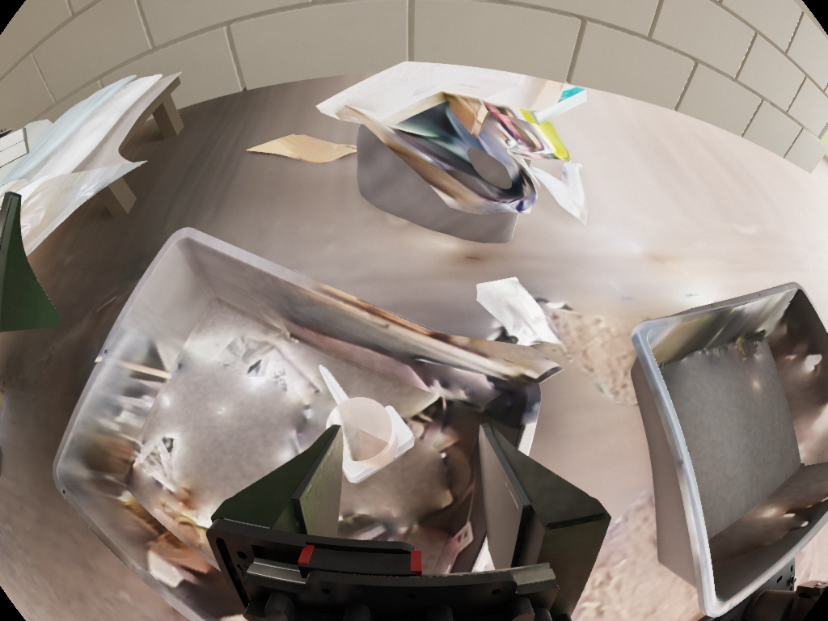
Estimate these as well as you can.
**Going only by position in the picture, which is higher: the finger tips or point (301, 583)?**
the finger tips

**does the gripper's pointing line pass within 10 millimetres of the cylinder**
no

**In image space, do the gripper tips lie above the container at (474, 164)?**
no

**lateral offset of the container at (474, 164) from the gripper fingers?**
62 millimetres to the right

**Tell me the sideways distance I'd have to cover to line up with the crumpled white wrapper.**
110 millimetres to the right

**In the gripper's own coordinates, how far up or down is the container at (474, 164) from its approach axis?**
198 millimetres up

